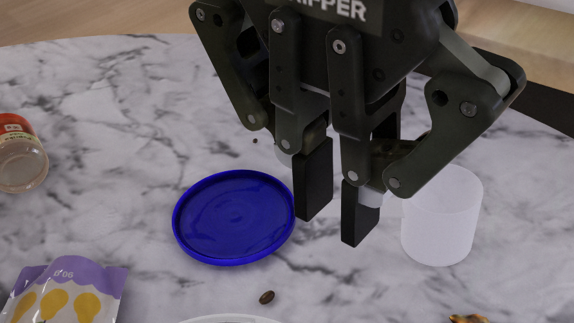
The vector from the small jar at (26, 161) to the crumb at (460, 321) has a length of 0.325 meters.
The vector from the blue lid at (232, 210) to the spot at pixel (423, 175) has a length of 0.244 meters.
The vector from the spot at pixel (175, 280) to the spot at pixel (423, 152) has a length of 0.242 meters.
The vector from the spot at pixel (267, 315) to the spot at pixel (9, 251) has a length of 0.193 meters.
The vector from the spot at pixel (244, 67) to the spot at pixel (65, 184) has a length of 0.278 meters.
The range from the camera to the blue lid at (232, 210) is 0.451 meters.
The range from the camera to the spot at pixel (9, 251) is 0.443 meters.
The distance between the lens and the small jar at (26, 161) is 0.472 meters.
